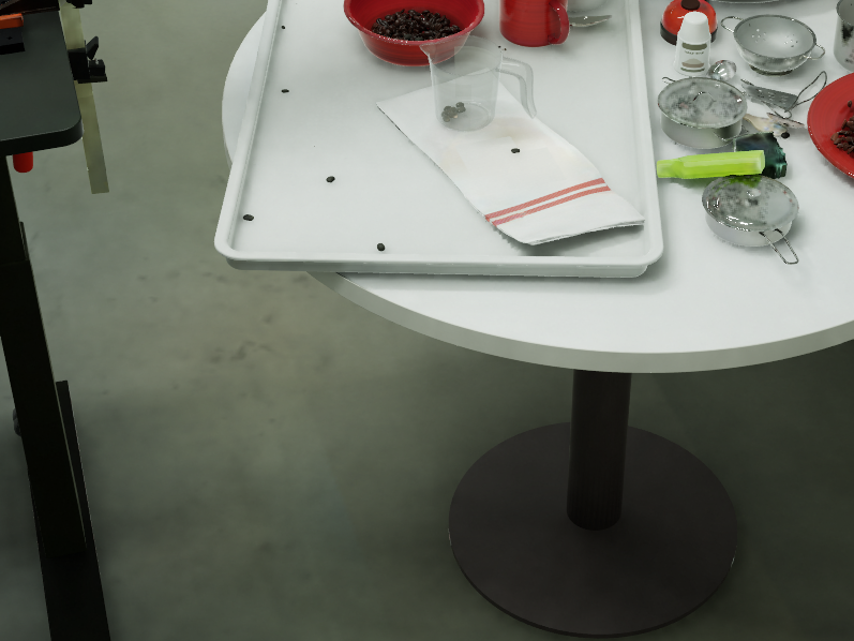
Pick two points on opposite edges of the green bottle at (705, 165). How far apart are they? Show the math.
Real span ~ 11.7 cm
Edge pixels: (657, 169), (764, 161)
Span in pixels = sqrt((764 - 657)**2 + (169 - 161)**2) = 107 px
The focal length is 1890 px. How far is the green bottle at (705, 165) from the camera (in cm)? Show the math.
Depth = focal length * real span / span in pixels = 1890 * 11.7 / 107 = 206.7 cm
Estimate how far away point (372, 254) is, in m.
1.877
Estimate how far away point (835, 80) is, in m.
2.167
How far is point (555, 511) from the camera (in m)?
2.592
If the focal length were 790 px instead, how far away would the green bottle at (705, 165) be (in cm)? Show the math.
Depth = focal length * real span / span in pixels = 790 * 11.7 / 107 = 86.4 cm
